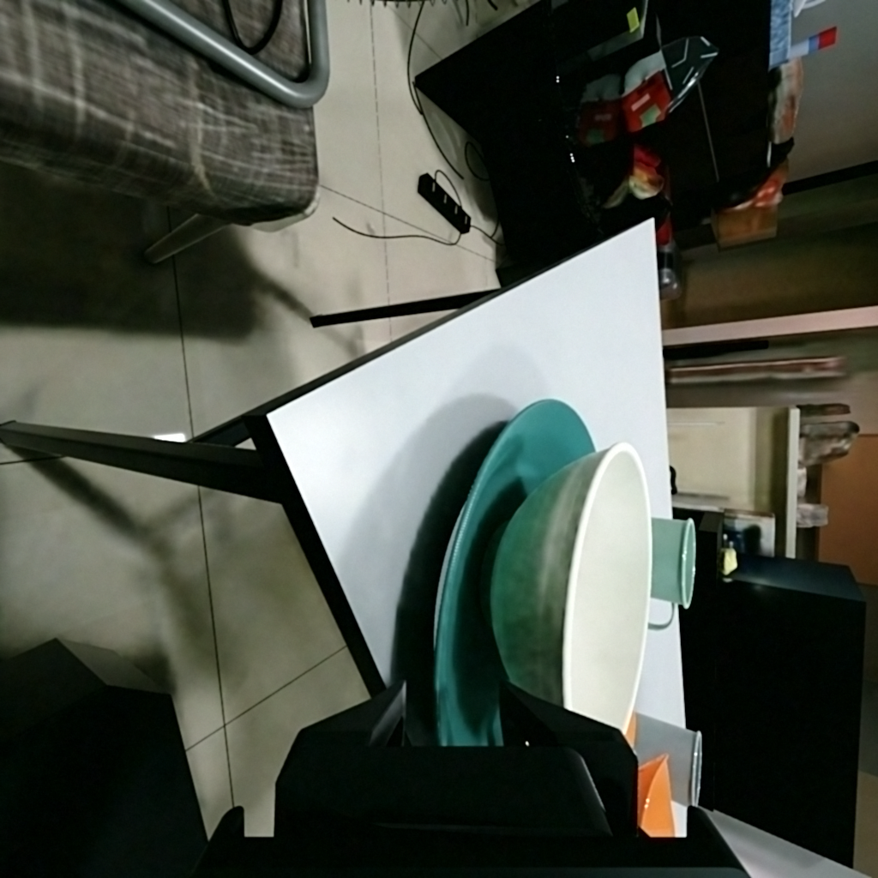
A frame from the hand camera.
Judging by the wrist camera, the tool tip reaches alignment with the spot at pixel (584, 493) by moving up.
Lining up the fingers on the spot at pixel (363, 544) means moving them 3.8 cm left and 6.0 cm up.
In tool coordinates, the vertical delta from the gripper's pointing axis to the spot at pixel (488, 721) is 6.8 cm down.
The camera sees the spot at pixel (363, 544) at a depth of 18.8 cm.
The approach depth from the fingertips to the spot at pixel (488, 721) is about 8.4 cm.
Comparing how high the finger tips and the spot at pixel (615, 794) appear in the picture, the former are higher.
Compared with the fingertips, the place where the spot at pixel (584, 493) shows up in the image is higher.
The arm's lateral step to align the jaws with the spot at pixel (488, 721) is 2.4 cm right.
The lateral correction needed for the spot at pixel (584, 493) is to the right.
